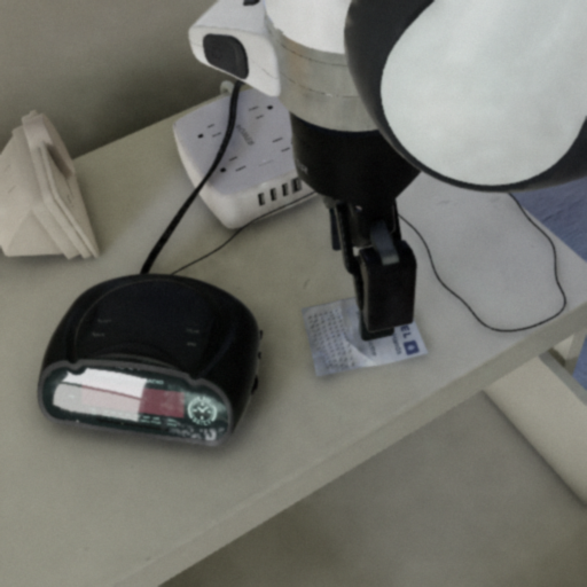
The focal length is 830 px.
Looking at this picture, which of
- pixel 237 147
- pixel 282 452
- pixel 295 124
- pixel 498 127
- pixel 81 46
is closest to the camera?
pixel 498 127

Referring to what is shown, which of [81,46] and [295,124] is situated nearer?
[295,124]

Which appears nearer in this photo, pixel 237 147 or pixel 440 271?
pixel 440 271

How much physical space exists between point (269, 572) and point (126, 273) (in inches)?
10.34

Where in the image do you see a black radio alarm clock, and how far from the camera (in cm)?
[148, 360], 50.9 cm

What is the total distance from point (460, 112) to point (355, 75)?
4.4 cm

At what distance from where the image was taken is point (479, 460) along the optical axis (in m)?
0.702

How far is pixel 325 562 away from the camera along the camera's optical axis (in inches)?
25.96

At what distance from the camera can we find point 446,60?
241 millimetres

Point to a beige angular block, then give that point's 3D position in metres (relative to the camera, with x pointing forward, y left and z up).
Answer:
(65,226), at (0.603, 0.166, 0.049)

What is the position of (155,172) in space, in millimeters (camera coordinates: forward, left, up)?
(689, 115, 101)

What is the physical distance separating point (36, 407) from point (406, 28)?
1.324 ft

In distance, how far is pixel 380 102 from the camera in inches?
10.48

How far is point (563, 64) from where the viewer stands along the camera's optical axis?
9.12 inches

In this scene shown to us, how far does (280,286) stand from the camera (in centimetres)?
60.3

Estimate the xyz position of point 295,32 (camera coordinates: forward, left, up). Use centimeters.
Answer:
(36.8, -0.1, 11.6)

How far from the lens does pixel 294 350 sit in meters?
0.567

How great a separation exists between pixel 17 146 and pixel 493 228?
366 mm

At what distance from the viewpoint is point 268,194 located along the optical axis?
62.2 centimetres
